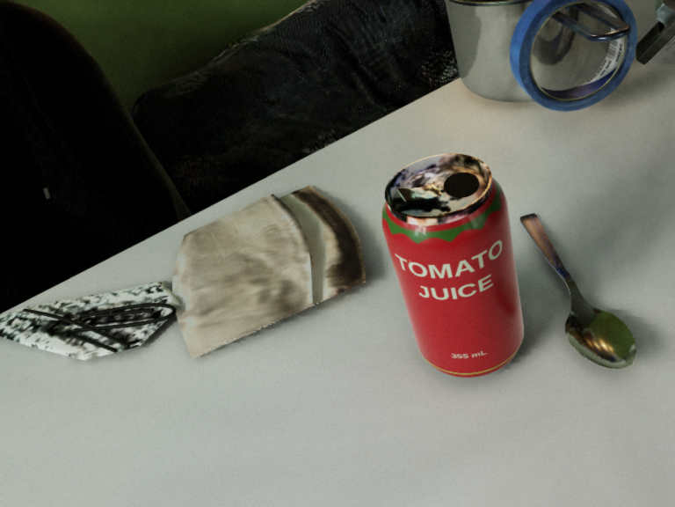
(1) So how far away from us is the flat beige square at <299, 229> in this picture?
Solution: approx. 0.507 m
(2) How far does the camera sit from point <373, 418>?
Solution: approx. 0.367 m
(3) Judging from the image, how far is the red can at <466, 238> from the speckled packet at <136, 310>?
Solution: approx. 0.303 m
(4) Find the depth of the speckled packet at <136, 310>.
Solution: approx. 0.494 m
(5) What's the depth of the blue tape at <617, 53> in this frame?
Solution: approx. 0.500 m
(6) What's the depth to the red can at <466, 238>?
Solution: approx. 0.297 m
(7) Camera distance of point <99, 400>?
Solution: approx. 0.442 m
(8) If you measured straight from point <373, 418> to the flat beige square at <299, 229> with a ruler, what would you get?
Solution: approx. 0.191 m
